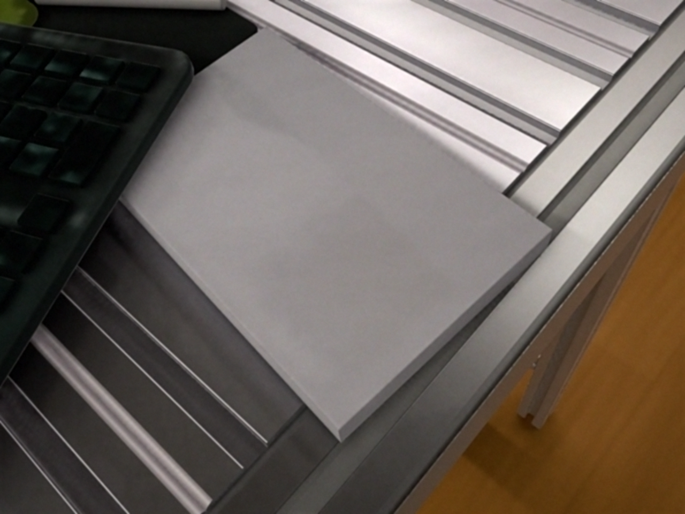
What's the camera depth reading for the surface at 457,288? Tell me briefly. 19.8 cm.
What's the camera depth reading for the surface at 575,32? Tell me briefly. 28.0 cm.
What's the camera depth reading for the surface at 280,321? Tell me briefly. 19.6 cm.
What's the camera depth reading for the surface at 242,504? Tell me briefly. 17.9 cm.
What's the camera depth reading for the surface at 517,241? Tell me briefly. 20.6 cm.
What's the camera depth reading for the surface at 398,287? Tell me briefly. 20.0 cm.
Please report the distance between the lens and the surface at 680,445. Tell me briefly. Its depth is about 90.3 cm.
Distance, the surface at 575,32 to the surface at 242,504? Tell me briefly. The distance is about 23.4 cm.
